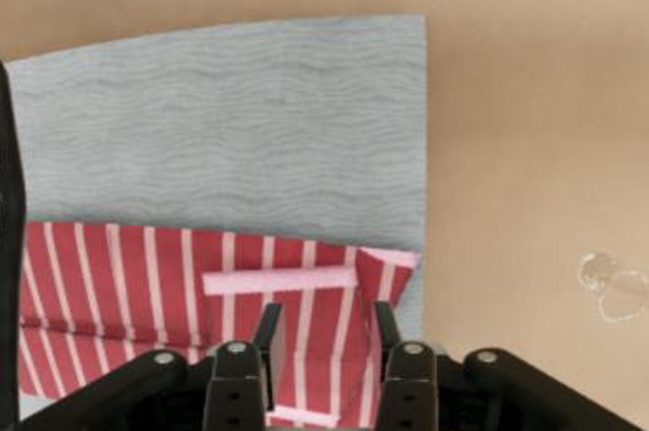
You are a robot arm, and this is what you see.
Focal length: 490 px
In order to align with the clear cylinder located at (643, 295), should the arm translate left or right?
right
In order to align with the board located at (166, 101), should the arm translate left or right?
left
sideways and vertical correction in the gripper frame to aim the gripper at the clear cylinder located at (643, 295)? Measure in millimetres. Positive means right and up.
(222, -43)
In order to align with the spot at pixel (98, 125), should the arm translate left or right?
left
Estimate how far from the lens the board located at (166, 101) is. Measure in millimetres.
280
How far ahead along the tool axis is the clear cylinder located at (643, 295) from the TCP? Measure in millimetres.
126
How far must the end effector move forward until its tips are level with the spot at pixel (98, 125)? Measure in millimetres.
135
